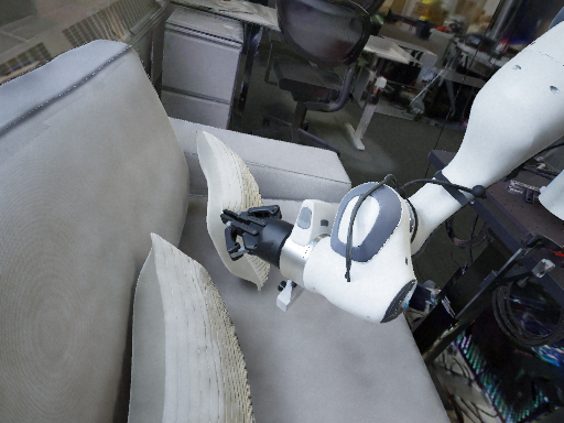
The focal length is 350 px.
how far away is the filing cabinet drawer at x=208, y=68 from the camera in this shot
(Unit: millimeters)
Roughly 1855 mm.

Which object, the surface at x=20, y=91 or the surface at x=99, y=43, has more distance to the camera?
My answer is the surface at x=99, y=43.

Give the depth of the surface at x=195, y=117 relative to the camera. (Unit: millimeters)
Somewhere near 2019 mm.

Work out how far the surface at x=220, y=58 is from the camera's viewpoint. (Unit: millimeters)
That's 1830 mm.

